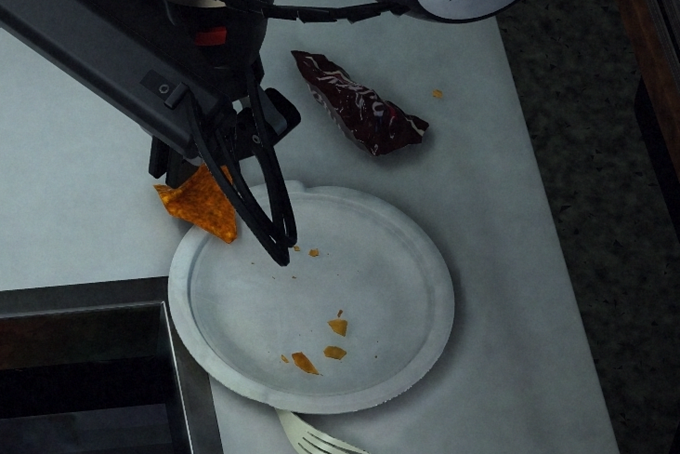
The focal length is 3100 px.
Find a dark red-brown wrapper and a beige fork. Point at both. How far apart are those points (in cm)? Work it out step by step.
Dark red-brown wrapper: at (332, 90), depth ~ 170.9 cm
Beige fork: at (299, 429), depth ~ 158.5 cm
Gap across the image ~ 17.9 cm
Depth gap = 170.9 - 158.5 = 12.4 cm
Distance = sqrt(gap across the image**2 + depth gap**2) = sqrt(17.9**2 + 12.4**2) = 21.8 cm
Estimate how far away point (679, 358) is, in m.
2.712
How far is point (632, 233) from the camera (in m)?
2.792
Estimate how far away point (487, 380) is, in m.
1.622
